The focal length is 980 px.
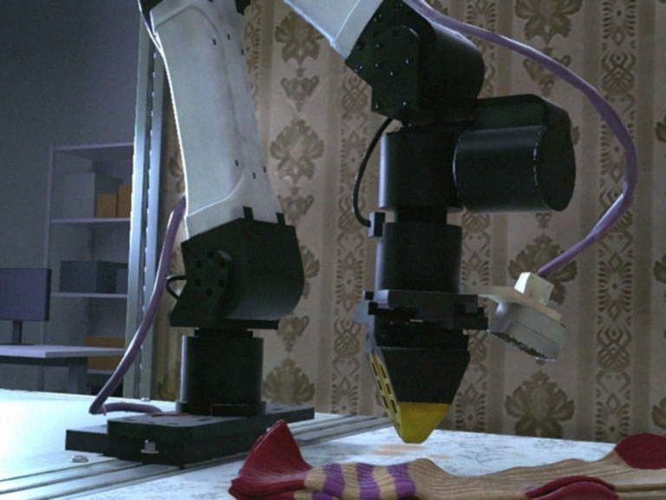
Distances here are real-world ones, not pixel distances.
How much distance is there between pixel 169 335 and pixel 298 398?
0.615ft

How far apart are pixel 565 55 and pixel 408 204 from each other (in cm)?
43.3

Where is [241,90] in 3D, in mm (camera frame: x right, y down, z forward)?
(-72, -125, 764)

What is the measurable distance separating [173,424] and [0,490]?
0.465ft

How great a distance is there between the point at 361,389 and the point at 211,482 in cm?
47.4

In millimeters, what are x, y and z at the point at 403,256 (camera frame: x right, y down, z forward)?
(46, 4, 630)

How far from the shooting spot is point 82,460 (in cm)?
64.0

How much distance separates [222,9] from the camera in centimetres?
77.7

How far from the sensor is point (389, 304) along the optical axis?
1.964 ft

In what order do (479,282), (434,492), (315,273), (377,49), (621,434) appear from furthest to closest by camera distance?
(315,273)
(479,282)
(621,434)
(377,49)
(434,492)

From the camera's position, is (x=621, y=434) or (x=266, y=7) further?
(x=266, y=7)

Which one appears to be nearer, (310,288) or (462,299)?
(462,299)

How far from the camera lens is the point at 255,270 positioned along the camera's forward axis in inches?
27.78

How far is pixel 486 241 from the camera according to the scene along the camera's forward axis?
1006mm

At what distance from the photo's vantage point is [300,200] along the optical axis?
3.618ft

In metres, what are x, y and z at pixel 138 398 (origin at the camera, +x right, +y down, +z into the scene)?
(-0.235, 0.180, 1.177)

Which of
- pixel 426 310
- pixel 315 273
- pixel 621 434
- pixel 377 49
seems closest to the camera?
pixel 426 310

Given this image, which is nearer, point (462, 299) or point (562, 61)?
point (462, 299)

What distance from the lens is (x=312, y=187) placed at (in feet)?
3.600

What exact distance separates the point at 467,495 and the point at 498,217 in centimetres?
52.2

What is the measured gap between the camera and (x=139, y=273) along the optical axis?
3.874 feet

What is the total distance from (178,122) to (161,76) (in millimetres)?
446

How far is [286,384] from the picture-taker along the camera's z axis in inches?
42.98
